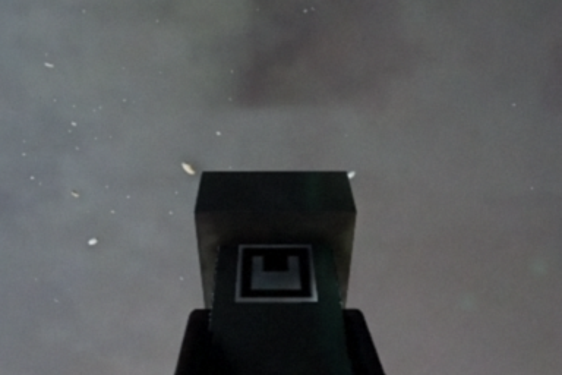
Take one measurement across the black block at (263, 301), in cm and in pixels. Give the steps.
Physical span ≈ 4.1 cm
Endpoints: (203, 302), (346, 300)
Span in pixels = √((346 - 203)² + (302 - 300)²) = 143 px
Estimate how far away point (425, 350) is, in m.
0.265
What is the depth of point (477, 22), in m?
0.171
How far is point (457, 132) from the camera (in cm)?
19.4
